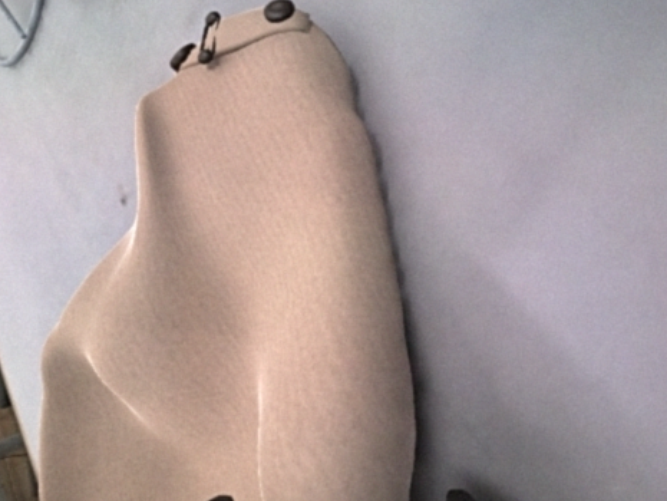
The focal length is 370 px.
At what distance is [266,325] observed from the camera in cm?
13.2

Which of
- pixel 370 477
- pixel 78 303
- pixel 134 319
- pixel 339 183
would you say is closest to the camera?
pixel 370 477

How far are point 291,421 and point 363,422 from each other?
0.059 ft

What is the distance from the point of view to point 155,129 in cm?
14.4

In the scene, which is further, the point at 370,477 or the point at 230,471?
the point at 230,471

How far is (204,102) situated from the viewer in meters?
0.14

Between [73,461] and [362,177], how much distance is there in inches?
7.00

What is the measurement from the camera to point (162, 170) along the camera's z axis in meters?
0.14

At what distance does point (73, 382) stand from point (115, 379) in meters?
0.04

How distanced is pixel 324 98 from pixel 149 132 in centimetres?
7.0

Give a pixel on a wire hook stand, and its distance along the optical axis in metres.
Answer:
(32, 29), 0.284 metres

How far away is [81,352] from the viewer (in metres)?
0.17

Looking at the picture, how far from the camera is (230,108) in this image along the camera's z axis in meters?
0.13

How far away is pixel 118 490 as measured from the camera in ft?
0.56

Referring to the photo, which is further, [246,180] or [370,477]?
[246,180]

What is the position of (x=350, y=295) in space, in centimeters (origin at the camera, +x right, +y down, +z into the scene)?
(0.5, 1.2, 10.1)

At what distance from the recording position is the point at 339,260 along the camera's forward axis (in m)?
0.11

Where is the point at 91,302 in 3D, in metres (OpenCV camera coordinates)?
(-0.099, 0.021, 0.161)
